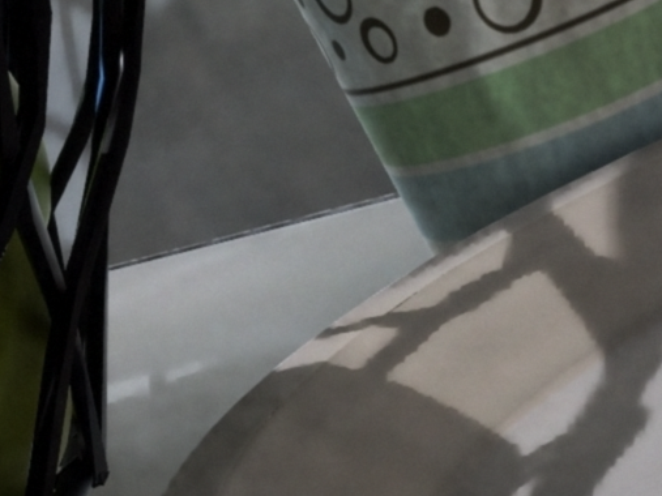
Let me know the depth of point x=67, y=269.

0.220 meters.

Seen from the camera, which is farther off, point x=92, y=324 or point x=150, y=223?

Point x=150, y=223.

Which sits in front relative to the camera, point x=495, y=184 or point x=152, y=30?

Point x=495, y=184.

Quick one: depth of point x=150, y=240?

0.513 meters.

Depth reading at point x=367, y=276?

0.392 meters.

